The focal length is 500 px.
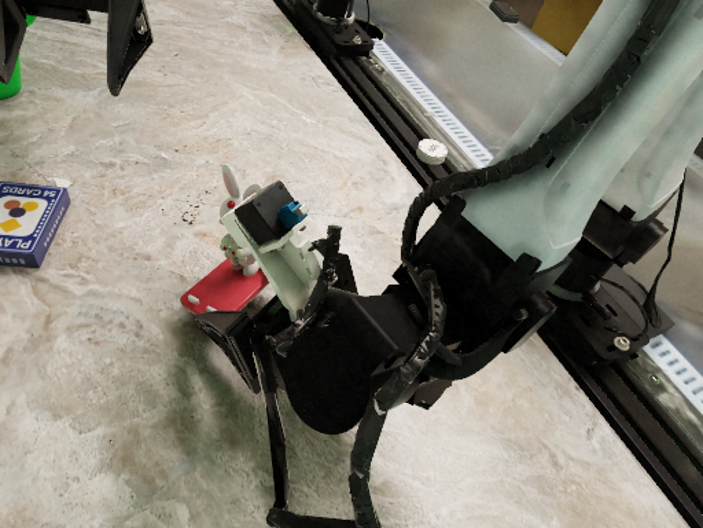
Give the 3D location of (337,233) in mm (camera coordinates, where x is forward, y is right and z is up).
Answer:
(339, -10, 21)

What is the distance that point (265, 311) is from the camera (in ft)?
1.180

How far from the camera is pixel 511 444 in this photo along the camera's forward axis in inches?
16.70

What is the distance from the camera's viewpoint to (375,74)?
0.806m

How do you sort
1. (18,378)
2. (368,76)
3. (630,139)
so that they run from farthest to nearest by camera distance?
(368,76) > (18,378) > (630,139)

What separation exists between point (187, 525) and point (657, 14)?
0.388 metres

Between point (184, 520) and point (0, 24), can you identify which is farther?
point (0, 24)

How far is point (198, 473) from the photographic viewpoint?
36.3cm

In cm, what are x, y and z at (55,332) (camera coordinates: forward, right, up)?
(41.4, -24.5, -5.6)

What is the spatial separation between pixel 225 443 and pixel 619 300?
0.427 metres

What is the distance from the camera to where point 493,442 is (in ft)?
1.387

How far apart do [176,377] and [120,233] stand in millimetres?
174

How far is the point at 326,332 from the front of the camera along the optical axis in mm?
263

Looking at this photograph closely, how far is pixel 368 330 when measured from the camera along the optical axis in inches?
9.81

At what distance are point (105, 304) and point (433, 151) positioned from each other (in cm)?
43.8

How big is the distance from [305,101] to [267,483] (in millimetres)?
529

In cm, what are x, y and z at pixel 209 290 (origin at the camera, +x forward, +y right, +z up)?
(43.6, -12.4, -2.3)

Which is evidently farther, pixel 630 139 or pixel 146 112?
pixel 146 112

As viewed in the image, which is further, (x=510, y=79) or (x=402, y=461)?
(x=510, y=79)

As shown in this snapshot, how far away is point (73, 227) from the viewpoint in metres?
0.490

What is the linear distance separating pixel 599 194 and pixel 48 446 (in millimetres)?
396

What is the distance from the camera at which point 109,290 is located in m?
0.450

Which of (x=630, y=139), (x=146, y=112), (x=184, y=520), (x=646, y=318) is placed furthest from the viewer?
(x=146, y=112)
